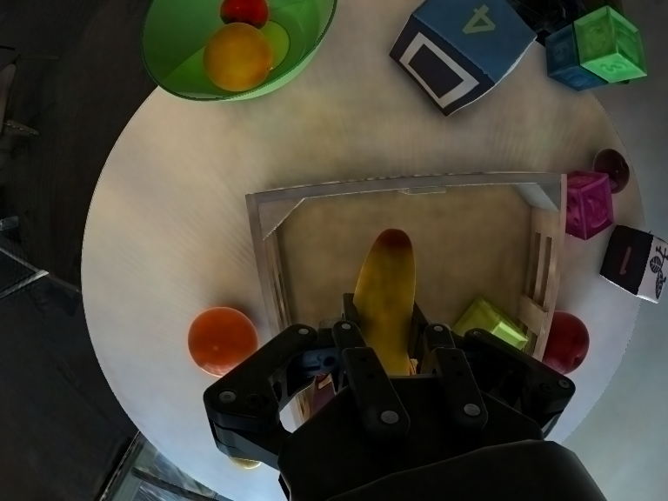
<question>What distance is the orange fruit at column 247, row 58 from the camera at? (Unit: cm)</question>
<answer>Roughly 17.9 centimeters from the viewpoint.</answer>
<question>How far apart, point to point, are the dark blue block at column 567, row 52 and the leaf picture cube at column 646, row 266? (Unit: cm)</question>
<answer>That's roughly 25.6 centimeters.</answer>
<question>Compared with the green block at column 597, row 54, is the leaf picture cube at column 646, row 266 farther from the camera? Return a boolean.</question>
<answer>True</answer>
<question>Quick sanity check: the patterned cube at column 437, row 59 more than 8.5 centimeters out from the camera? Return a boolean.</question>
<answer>True</answer>
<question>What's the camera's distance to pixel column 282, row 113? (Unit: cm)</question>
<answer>Somewhere near 24.2 centimeters.</answer>
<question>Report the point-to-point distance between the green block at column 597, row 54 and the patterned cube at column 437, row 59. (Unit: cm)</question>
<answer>Looks like 17.2 centimeters.</answer>
